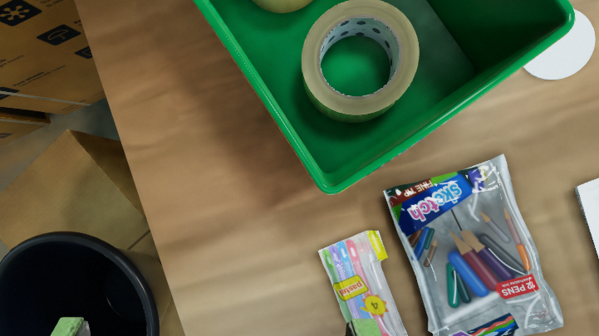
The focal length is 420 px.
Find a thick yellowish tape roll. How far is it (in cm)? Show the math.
Location: (321, 94)
Edges: (317, 19), (398, 99)
Size in pixels = sqrt((398 - 317)^2 + (99 - 19)^2) = 114 px
Real size: about 11.3 cm
Depth = focal length * real size / size in pixels = 420 * 11.3 / 114 = 41.6 cm
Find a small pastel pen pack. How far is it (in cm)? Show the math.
Location: (360, 258)
Edges: (342, 314), (392, 295)
Size in pixels = sqrt((392 - 342)^2 + (314 - 295)^2) = 53 px
Real size: about 5.9 cm
Depth = focal length * real size / size in pixels = 420 * 5.9 / 53 = 46.8 cm
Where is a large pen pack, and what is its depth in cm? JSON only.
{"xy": [484, 231], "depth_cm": 43.4}
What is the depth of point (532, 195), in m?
0.443
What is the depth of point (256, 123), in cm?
48.6
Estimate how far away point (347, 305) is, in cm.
47.2
